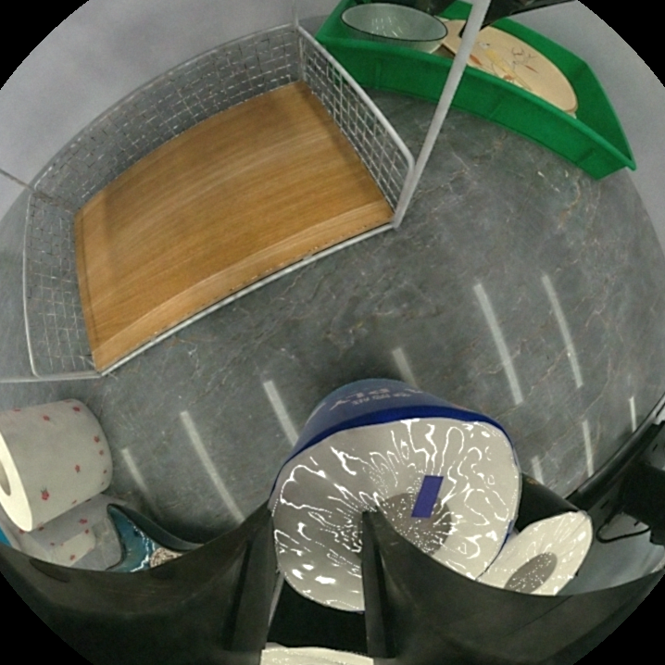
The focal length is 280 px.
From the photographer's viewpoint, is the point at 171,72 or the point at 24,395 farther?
the point at 24,395

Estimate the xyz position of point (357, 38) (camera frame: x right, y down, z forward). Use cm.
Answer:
(2.5, -28.9, 17.0)

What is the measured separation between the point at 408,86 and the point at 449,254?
0.609 ft

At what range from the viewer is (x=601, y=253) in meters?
0.201

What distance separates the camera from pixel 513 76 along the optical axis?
184 millimetres

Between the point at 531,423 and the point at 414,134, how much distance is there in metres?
0.282

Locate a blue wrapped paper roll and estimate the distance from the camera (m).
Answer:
(379, 440), 0.091 m

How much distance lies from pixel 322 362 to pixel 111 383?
0.674 feet

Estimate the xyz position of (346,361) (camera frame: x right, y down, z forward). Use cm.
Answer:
(1.0, 2.1, 20.4)

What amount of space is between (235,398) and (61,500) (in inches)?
7.71

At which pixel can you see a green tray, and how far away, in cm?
(551, 129), 17.6 cm

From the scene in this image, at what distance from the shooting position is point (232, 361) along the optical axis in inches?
8.16

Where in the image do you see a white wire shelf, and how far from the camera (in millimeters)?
(396, 219), 190 millimeters

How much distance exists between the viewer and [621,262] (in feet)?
0.653

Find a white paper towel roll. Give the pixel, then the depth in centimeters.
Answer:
(61, 496), 13.0 centimeters

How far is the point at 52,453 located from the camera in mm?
136

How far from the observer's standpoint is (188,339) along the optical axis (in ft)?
0.687

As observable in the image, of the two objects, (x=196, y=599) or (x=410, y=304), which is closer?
(x=196, y=599)

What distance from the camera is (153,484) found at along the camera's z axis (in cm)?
20.4

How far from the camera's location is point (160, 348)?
0.688 feet
